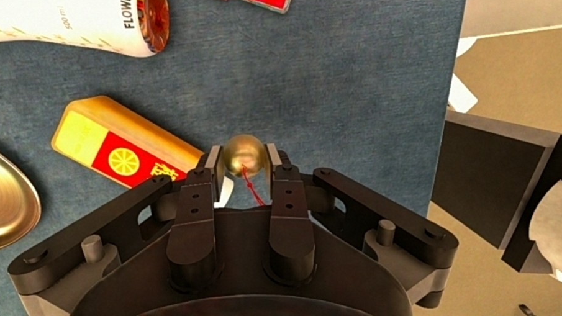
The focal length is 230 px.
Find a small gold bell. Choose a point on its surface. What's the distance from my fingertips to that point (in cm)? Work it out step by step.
Where the fingertips would meet: pixel (243, 161), depth ≈ 15.5 cm
Small gold bell: pixel (245, 150), depth ≈ 14.6 cm
Ahead = object depth - fingertip depth = 14.6 - 15.5 = -0.9 cm
Right of the fingertips ≈ 0.1 cm
Down from the fingertips ≈ -0.8 cm
Straight-line distance = sqrt(ahead^2 + right^2 + down^2) = sqrt((-0.9)^2 + 0.1^2 + (-0.8)^2) = 1.2 cm
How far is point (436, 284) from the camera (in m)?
0.070
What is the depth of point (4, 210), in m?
0.246
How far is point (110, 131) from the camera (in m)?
0.177
